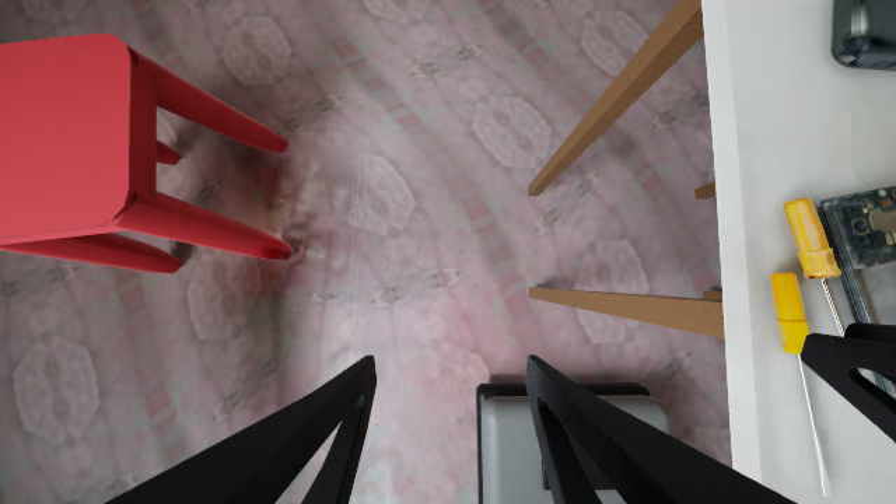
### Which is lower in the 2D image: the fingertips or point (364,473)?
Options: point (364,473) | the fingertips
point (364,473)

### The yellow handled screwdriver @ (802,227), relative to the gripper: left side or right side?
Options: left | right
right

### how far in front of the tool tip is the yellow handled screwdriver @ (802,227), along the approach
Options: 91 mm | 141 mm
91 mm

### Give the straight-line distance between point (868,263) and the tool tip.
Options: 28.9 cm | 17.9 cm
28.9 cm

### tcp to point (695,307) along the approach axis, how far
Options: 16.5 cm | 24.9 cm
16.5 cm

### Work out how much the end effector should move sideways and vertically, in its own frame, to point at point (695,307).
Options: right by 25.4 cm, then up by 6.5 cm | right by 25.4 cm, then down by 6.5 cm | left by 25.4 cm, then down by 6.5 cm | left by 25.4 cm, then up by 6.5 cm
right by 25.4 cm, then down by 6.5 cm

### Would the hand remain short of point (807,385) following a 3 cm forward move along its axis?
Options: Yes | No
Yes

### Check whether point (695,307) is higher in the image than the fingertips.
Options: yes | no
yes

